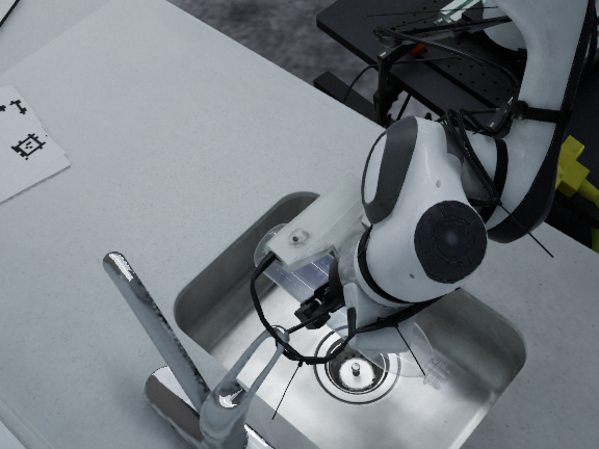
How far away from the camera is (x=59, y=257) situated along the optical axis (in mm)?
1007

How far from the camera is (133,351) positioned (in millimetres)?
922

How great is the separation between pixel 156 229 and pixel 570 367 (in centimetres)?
54.5

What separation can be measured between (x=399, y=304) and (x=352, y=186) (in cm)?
15.0

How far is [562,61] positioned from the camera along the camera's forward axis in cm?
69.9

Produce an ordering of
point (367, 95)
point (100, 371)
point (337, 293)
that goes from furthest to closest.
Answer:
point (367, 95) > point (100, 371) > point (337, 293)

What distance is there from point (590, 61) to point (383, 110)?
34.4cm

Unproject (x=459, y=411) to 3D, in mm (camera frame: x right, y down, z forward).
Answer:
(211, 247, 1017)

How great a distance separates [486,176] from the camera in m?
0.71

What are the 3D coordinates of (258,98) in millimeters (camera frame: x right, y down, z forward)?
(-62, -191, 1157)

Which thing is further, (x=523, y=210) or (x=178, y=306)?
(x=178, y=306)

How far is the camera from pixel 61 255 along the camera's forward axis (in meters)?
1.01

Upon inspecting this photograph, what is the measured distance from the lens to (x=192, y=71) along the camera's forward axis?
1.20m

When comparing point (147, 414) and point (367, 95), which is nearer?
point (147, 414)

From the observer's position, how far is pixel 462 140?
723 mm

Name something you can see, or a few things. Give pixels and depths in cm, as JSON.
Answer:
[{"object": "faucet lever handle", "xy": [232, 418], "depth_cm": 76.2}, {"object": "chrome faucet spout", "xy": [140, 300], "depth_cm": 81.1}]

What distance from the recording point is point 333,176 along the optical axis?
1.06 meters

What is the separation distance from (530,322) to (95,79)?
29.30 inches
